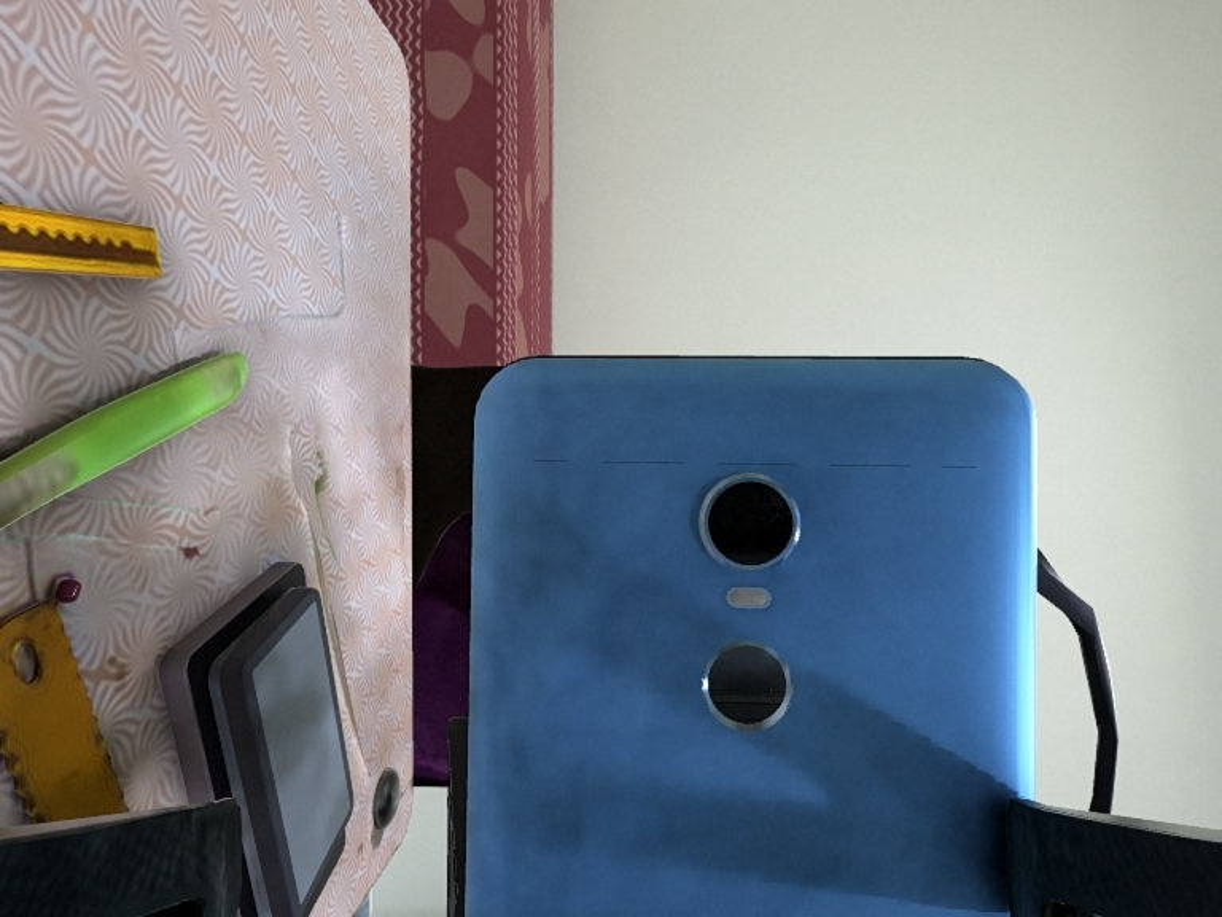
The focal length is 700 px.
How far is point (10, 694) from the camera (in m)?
0.160
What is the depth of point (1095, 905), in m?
0.068
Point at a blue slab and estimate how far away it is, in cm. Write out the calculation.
Location: (622, 462)
Opposite edges: (467, 635), (1035, 638)
Size in pixels = √((1035 - 467)² + (638 - 635)²) = 568 px
Physical size ≈ 7.2 cm
Depth = focal length × physical size / size in pixels = 700 × 7.2 / 568 = 8.9 cm
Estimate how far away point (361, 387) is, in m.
0.349
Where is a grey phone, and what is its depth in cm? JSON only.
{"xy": [301, 721], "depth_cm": 24.4}
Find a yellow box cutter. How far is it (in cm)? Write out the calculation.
Location: (83, 241)
Opposite edges: (78, 275), (82, 216)
Size in pixels = √((82 - 78)² + (275 - 216)²) = 59 px
Physical size ≈ 1.4 cm
Depth = focal length × physical size / size in pixels = 700 × 1.4 / 59 = 16.6 cm
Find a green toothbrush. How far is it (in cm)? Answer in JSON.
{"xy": [35, 473], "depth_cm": 15.6}
